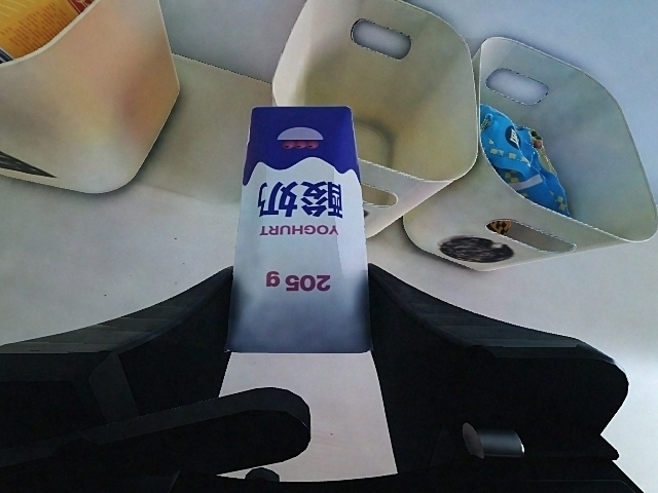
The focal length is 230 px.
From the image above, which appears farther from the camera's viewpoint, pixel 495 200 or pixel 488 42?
pixel 488 42

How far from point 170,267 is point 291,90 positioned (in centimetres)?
23.2

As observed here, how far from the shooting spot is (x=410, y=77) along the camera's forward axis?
326mm

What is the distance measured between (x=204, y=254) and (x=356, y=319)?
0.23 metres

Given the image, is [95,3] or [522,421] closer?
[522,421]

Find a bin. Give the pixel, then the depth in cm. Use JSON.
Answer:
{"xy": [85, 123], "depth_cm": 17.5}

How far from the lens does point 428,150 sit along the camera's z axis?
27.8 centimetres

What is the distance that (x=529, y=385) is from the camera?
0.122ft

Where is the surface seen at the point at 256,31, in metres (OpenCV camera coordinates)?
(-0.104, -0.296, 0.311)

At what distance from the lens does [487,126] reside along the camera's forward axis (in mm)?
280

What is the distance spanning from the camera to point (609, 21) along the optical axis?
0.29 meters

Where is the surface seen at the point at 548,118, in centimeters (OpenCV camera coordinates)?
(29.5, -17.6, 35.4)

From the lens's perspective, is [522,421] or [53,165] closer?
[522,421]

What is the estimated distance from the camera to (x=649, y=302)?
41.8 cm

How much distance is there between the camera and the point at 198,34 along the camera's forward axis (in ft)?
1.04

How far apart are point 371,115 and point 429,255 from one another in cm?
23.7

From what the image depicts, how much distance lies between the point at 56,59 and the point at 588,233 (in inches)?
16.49

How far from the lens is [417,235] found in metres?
0.31
